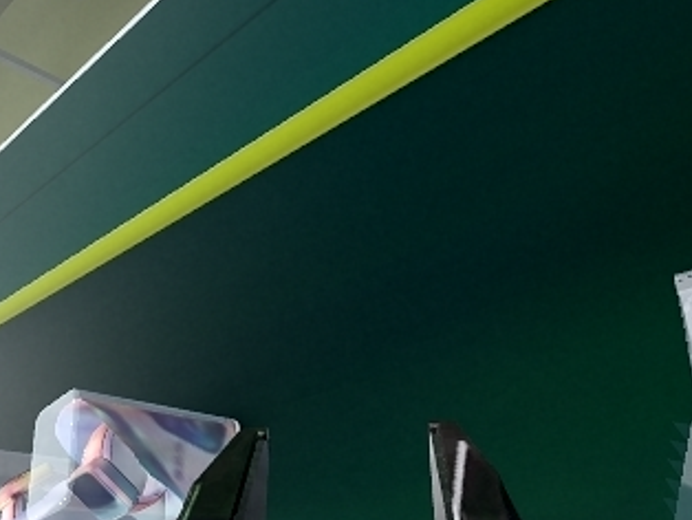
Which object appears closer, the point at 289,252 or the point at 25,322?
the point at 289,252

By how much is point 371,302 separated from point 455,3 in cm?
21.5

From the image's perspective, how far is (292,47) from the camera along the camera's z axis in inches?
24.80

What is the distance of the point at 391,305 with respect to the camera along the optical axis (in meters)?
0.45

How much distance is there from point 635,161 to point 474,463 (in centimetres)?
29.7

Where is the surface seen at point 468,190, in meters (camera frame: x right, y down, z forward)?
(0.075, -0.042, 0.437)

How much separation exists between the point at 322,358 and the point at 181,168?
0.31 meters

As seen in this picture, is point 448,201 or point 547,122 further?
point 448,201

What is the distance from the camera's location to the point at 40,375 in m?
0.80

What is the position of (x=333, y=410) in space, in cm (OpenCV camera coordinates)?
(-0.8, 9.8, 45.9)

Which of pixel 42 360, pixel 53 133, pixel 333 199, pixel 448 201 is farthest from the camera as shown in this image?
pixel 53 133

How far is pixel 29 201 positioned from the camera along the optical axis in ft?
3.27

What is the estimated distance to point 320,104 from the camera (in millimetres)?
571

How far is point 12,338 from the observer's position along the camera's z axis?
35.34 inches

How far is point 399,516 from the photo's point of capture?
0.40m

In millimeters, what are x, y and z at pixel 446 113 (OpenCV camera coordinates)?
(67, -97, 472)

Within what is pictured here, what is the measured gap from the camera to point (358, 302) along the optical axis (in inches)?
18.70

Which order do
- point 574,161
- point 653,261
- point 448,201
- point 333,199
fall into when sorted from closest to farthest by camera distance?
point 653,261 → point 574,161 → point 448,201 → point 333,199

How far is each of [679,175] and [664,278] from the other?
0.173 ft

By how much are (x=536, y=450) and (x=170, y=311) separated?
39.1cm

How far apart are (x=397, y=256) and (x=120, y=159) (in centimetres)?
47.4

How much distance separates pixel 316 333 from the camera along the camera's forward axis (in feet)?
1.62

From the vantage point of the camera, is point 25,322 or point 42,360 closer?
point 42,360
